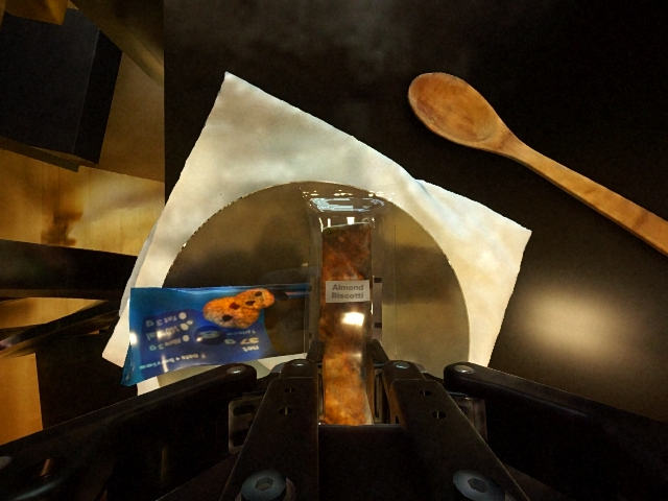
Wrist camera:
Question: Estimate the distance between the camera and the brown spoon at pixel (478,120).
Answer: 22.0 cm

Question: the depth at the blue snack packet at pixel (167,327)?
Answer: 13.5 cm

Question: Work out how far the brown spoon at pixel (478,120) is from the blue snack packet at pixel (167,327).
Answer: 26.3 cm

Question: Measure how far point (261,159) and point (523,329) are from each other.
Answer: 25.1 cm

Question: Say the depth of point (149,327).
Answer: 13.2 cm

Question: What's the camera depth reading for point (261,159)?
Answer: 20.6 cm

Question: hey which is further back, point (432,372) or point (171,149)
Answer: point (171,149)

